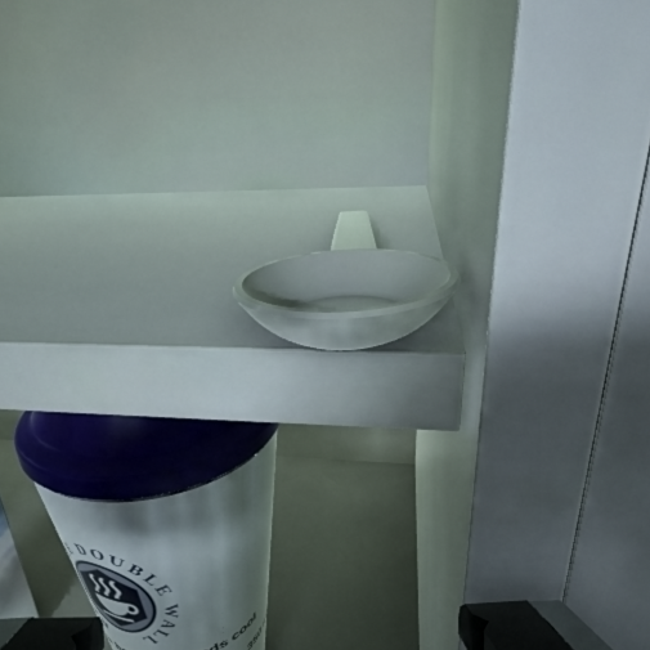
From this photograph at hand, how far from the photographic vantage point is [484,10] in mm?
98

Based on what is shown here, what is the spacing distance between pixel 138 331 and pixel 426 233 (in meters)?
0.121

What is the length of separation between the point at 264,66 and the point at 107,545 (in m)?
0.264

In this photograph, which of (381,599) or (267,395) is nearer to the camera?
(267,395)

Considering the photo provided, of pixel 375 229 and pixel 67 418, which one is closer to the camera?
pixel 67 418

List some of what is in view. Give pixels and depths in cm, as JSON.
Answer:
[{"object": "white spoon", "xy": [297, 303], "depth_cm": 12.8}]

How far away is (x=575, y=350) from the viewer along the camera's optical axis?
82mm

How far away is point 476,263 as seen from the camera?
0.319ft

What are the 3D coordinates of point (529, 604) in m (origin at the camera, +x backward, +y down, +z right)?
(-0.080, 0.041, 0.030)

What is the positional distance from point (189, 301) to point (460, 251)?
0.221ft

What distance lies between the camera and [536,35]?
6.9 cm

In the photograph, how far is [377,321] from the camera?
0.314 ft

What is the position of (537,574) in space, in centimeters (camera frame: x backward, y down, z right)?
(-9.7, 4.4, 3.7)

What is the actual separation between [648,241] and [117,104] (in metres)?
0.334

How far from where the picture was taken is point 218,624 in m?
0.197

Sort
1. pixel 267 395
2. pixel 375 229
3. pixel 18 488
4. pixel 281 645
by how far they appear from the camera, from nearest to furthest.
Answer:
pixel 267 395 → pixel 375 229 → pixel 281 645 → pixel 18 488

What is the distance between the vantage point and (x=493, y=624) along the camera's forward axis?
75 mm

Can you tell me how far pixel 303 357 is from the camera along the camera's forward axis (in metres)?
0.110
